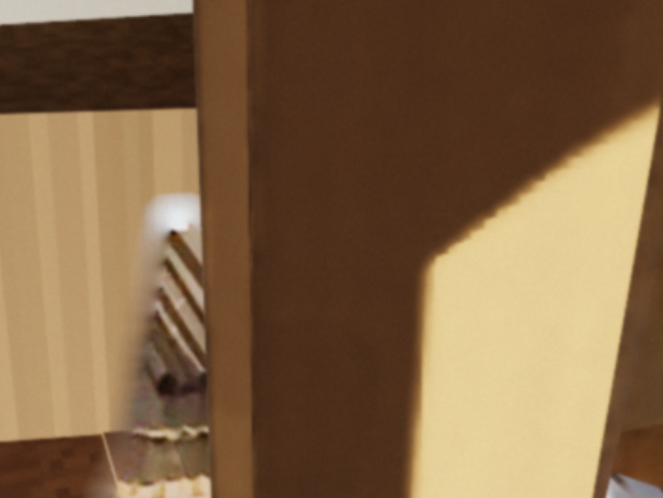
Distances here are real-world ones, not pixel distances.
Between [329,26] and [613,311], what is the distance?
0.05 metres

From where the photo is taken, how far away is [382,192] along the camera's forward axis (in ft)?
0.39

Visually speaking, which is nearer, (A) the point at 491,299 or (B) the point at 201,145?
(B) the point at 201,145

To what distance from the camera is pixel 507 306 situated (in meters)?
0.13

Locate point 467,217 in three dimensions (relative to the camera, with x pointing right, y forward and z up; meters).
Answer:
(0.015, 0.120, 0.004)

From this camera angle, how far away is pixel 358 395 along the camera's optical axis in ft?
0.43

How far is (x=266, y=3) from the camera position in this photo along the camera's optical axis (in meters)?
0.11

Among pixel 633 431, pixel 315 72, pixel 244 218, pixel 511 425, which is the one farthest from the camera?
pixel 633 431

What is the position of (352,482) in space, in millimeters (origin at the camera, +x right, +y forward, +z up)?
(3, 137, -29)

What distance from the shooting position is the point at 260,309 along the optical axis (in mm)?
124

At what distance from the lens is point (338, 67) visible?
11.1 cm

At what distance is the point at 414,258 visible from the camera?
0.402 ft

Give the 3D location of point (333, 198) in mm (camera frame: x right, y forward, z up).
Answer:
(0, 118, 5)

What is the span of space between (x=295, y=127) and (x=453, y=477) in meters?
0.05

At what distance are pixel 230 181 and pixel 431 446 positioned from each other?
0.07 metres

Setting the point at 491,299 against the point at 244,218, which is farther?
the point at 491,299

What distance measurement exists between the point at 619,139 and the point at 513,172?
0.01m

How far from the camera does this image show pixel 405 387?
13.1 centimetres

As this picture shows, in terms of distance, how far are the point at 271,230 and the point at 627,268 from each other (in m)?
0.04

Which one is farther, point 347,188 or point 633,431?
point 633,431

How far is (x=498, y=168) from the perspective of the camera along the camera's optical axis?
0.12 meters

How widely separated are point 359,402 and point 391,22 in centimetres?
4.7

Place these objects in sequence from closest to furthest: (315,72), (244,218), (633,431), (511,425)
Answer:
1. (244,218)
2. (315,72)
3. (511,425)
4. (633,431)
